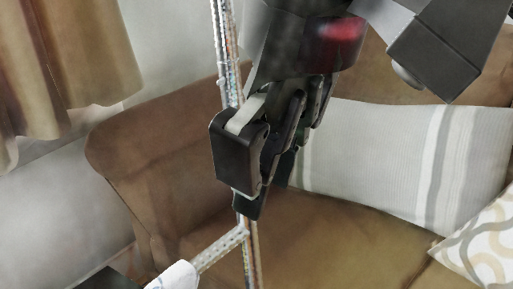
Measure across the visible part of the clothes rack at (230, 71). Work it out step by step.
Actual size ≈ 2.4 cm
Edge pixels: (216, 55), (238, 53)
Size in pixels = √((238 - 216)² + (55 - 53)²) = 22 px
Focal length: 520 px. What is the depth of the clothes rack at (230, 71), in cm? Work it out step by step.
Depth = focal length × actual size / size in pixels = 520 × 2.4 / 22 = 56.7 cm
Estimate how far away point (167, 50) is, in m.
1.74
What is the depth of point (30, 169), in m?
1.46
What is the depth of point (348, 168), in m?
1.38
